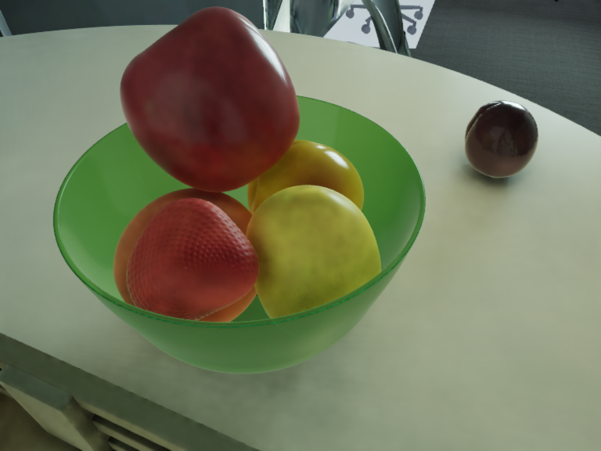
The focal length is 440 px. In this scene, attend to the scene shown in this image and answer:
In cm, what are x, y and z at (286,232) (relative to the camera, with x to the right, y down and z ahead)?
(-0.5, 0.2, 15.3)

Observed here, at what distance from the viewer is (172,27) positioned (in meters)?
0.55

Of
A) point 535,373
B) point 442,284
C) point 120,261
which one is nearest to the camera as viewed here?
point 120,261

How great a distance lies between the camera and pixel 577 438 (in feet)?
0.63

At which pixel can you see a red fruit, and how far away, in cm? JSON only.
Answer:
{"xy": [196, 243], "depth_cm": 13.9}

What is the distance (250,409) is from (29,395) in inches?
3.55

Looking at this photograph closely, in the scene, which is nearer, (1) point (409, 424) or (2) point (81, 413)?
(2) point (81, 413)

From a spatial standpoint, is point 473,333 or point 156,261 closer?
point 156,261

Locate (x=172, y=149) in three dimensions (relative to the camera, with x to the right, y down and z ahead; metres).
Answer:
(-0.051, -0.030, 0.173)

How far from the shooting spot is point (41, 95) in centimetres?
41.6

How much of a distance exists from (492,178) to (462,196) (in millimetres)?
35

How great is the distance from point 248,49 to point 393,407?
0.17m

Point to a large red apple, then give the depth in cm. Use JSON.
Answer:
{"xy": [199, 98], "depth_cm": 16.6}

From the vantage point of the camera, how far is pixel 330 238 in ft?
0.50

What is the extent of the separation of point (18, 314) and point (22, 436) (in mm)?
75

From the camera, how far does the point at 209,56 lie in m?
0.17

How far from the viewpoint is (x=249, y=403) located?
0.20 metres

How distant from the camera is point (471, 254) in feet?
0.89

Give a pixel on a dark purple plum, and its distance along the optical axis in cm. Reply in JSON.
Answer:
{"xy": [493, 139], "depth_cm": 30.2}

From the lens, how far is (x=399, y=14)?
1.15 meters
